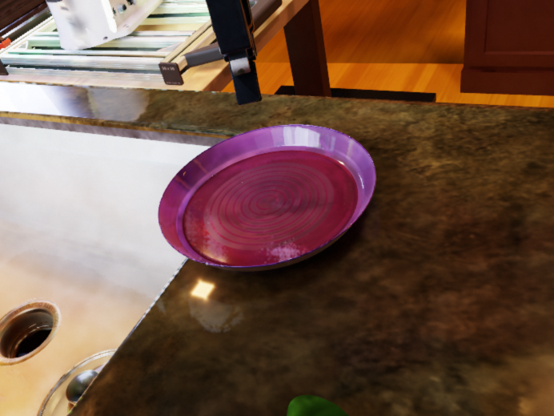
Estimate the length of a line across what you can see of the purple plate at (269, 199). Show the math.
Real size ≈ 18.8 cm
Edges: (159, 225), (376, 171)
Size in pixels = sqrt((376 - 159)^2 + (225 - 171)^2) = 224 px
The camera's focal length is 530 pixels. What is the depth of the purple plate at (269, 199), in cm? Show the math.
Distance from the camera = focal length * real size / size in pixels = 530 * 18.8 / 224 = 44.5 cm
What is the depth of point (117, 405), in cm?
35.1
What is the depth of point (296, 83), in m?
1.918
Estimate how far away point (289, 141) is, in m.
0.508
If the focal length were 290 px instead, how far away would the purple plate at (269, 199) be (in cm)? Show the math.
Distance from the camera = focal length * real size / size in pixels = 290 * 18.8 / 224 = 24.3 cm
